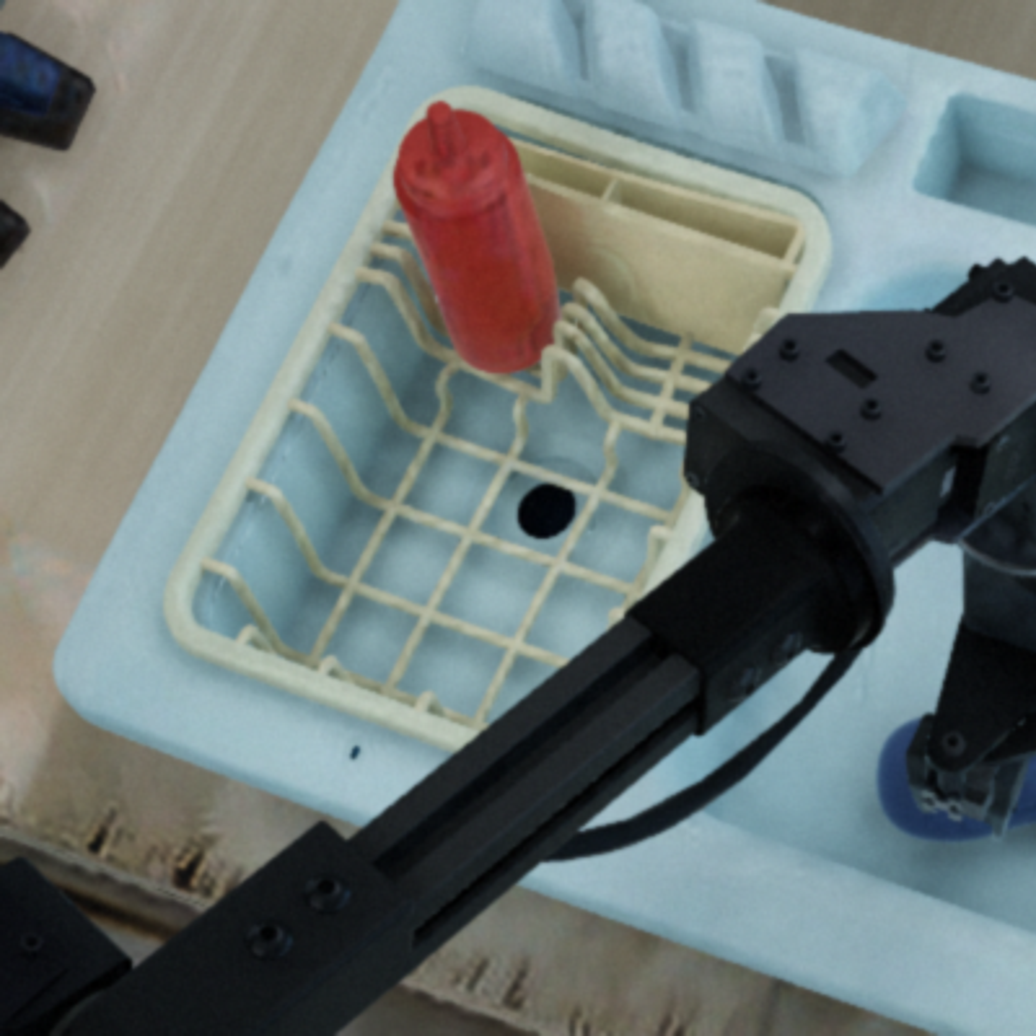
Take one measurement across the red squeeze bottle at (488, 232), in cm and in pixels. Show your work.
Physical size ~ 3.3 cm
Edge pixels: (420, 255), (538, 216)
Size in the image = sqrt((538 - 420)**2 + (255 - 216)**2) = 124 px
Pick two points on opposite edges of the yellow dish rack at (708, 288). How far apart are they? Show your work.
Physical size ~ 18.3 cm
Edge pixels: (353, 714), (652, 147)
Size in the image = sqrt((652 - 353)**2 + (714 - 147)**2) = 641 px
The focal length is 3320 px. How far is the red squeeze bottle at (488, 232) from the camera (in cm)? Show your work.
Distance from the camera = focal length * physical size / size in the image = 3320 * 3.3 / 124 = 88.4 cm
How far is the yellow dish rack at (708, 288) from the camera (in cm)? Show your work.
Distance from the camera = focal length * physical size / size in the image = 3320 * 18.3 / 641 = 94.8 cm
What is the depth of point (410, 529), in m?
0.952
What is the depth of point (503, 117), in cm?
93.8
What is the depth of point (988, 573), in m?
0.779
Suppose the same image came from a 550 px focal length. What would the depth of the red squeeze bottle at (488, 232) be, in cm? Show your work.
Distance from the camera = focal length * physical size / size in the image = 550 * 3.3 / 124 = 14.6 cm
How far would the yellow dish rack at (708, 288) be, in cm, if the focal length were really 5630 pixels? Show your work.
Distance from the camera = focal length * physical size / size in the image = 5630 * 18.3 / 641 = 160.7 cm
